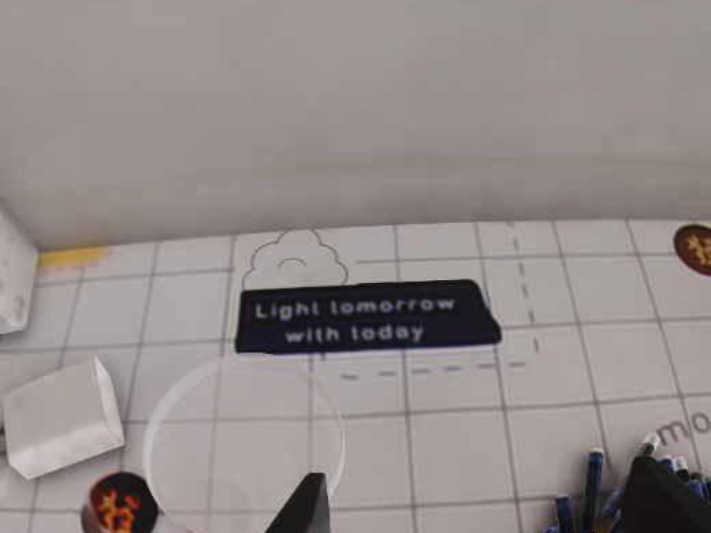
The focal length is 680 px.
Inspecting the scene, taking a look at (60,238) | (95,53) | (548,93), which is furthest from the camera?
(60,238)

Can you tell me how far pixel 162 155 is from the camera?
1.172 ft

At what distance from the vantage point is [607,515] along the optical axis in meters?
0.279

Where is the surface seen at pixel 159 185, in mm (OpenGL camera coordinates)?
(-112, 48, -374)

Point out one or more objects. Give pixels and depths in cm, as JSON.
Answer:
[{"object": "clear round plastic jar lid", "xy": [226, 444], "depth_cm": 31.9}, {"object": "white charger plug", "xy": [86, 405], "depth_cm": 30.9}]

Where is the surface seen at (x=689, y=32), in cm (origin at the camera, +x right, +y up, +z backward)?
(16.2, 12.2, -29.5)

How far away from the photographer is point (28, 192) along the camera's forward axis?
371mm

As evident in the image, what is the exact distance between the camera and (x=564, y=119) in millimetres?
343

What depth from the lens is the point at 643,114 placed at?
33.8 centimetres

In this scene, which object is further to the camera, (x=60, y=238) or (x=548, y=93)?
(x=60, y=238)

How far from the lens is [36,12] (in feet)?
0.926

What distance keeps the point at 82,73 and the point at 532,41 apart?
0.219 m

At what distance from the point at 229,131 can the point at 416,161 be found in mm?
102

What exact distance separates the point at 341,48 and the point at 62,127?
0.154 meters

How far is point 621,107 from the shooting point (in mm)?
335

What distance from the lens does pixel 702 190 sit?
1.249 ft

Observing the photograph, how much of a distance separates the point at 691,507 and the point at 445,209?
1.045 ft
